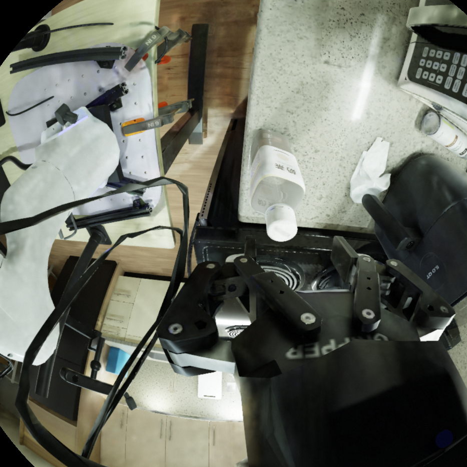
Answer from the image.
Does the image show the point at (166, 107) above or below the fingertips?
above
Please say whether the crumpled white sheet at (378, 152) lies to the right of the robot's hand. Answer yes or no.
yes
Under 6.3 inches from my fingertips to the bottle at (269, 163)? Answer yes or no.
yes
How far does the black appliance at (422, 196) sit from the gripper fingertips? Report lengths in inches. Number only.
12.3
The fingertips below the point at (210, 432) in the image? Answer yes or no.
no
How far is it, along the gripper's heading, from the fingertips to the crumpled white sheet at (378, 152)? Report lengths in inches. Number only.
8.8
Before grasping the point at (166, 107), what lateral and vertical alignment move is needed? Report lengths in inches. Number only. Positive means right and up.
-8.7, 7.2
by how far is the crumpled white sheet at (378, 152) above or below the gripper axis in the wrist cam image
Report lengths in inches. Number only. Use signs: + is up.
3.4
